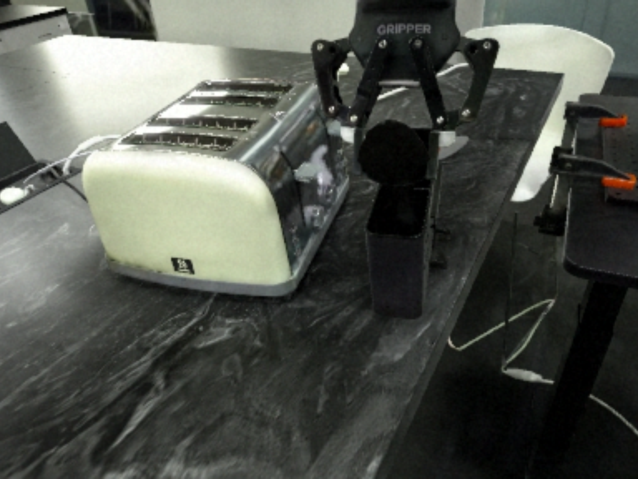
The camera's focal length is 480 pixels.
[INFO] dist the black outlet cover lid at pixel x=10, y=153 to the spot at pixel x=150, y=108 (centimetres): 33
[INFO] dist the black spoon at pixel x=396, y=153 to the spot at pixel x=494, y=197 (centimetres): 41
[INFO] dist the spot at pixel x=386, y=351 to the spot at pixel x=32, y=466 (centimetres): 33
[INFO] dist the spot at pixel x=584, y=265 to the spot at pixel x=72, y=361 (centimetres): 58
